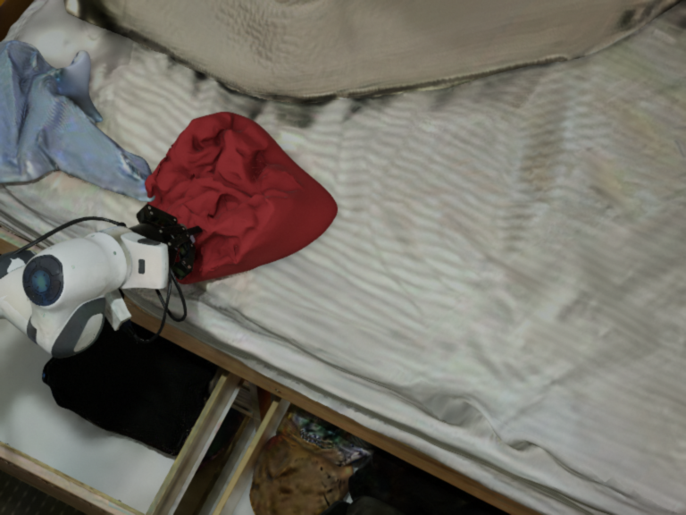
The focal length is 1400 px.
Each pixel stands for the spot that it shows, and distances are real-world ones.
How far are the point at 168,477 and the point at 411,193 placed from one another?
0.748 meters

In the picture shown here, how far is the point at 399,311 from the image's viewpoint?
7.468 ft

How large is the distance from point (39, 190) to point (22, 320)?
0.431 meters

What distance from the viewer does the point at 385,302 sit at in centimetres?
228.1

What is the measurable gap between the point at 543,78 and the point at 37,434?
123.5 cm

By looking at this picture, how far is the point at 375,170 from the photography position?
2.357 metres

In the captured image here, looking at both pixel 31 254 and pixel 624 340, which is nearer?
pixel 31 254

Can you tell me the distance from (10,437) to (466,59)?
119.8 centimetres

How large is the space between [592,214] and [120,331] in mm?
1012

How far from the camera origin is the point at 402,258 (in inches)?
90.28

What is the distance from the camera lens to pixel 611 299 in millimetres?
2272

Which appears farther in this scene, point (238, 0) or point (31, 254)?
point (238, 0)

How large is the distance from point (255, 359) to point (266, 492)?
412 millimetres

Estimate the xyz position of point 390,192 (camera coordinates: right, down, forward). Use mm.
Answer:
(80, -109, 2343)

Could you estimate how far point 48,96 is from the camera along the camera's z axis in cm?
229.8

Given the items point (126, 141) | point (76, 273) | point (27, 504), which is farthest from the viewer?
point (27, 504)

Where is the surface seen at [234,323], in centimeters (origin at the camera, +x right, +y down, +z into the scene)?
(-18.2, 11.0, 234.9)

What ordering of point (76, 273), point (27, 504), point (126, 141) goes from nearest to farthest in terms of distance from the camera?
point (76, 273) < point (126, 141) < point (27, 504)

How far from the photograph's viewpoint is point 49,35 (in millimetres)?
2442

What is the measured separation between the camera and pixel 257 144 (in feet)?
7.536

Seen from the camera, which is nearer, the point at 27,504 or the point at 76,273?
the point at 76,273

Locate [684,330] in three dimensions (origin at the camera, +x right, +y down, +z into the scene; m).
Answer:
(0.552, 0.118, 2.259)

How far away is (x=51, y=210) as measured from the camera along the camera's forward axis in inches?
92.75
